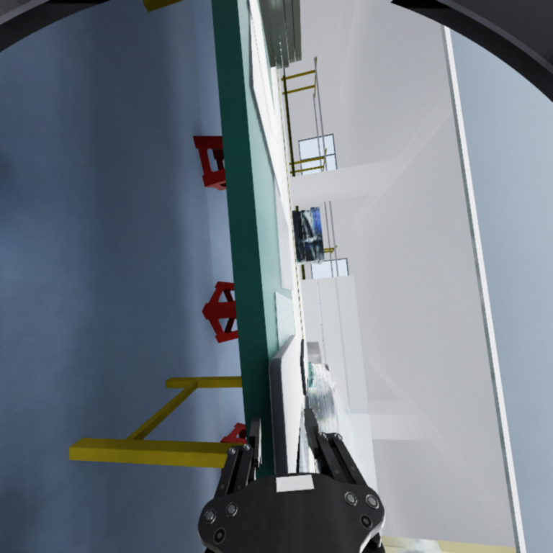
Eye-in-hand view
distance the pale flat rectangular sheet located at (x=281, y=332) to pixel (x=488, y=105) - 83.0cm
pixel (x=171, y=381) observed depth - 104.8cm
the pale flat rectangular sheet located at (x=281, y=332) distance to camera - 26.7cm
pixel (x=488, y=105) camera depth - 53.1cm
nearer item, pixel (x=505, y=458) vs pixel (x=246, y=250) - pixel (x=246, y=250)
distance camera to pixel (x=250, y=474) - 12.3cm
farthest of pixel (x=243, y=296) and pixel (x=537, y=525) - pixel (x=537, y=525)
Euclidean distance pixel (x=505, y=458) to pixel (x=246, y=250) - 84.9cm
